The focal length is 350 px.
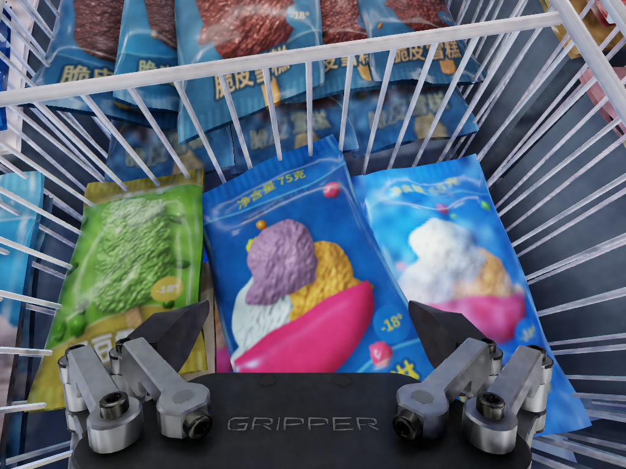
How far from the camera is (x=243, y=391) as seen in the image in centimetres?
8.9

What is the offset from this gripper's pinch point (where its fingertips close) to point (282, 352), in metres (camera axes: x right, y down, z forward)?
(-0.013, 0.026, -0.013)

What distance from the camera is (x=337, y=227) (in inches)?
7.91

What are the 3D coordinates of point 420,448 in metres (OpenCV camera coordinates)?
(0.022, 0.043, 0.071)

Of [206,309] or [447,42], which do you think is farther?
[447,42]

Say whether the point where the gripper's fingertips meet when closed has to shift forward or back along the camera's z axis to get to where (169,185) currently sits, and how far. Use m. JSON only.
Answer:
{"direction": "forward", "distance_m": 0.038}

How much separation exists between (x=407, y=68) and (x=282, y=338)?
0.620ft

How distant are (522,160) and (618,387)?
0.156 meters

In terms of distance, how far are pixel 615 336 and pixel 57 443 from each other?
309 millimetres

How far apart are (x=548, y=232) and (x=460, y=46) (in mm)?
143

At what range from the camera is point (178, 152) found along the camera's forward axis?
0.240 metres

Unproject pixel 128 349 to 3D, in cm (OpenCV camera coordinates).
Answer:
(-5.1, 3.2, 9.7)

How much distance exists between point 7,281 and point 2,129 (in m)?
0.073

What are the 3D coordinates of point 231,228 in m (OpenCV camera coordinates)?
(-0.047, -0.004, 0.204)

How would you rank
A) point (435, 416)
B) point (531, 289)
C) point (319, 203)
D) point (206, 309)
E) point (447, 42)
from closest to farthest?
1. point (435, 416)
2. point (206, 309)
3. point (319, 203)
4. point (447, 42)
5. point (531, 289)

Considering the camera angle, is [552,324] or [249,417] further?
[552,324]

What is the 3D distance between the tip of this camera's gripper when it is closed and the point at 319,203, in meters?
0.054

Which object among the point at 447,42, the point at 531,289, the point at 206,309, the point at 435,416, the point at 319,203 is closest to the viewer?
the point at 435,416

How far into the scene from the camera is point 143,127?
0.239m

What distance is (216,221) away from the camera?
0.209 meters

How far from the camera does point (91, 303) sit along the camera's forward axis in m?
0.168

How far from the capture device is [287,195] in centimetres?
21.2

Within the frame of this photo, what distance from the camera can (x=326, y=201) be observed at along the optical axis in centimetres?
20.7

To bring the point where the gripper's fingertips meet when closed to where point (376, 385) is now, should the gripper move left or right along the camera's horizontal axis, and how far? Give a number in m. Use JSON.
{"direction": "right", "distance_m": 0.019}

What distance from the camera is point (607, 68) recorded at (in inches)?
5.82

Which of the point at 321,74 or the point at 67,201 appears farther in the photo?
the point at 67,201

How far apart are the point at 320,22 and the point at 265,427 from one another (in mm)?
242
